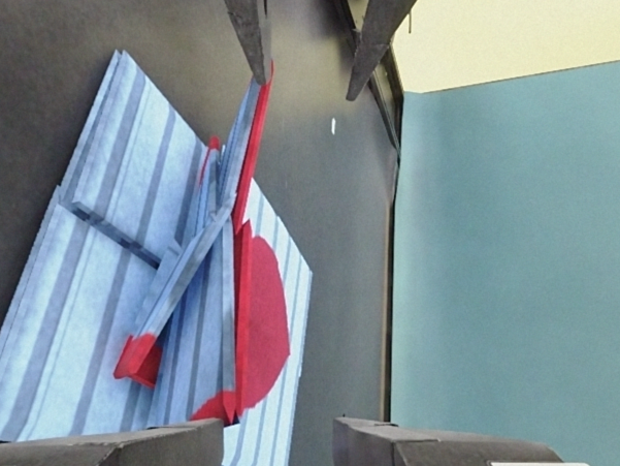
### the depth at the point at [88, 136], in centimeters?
Roughly 19.7 cm

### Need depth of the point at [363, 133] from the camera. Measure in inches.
Roughly 26.9 in

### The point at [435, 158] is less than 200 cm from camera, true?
Yes

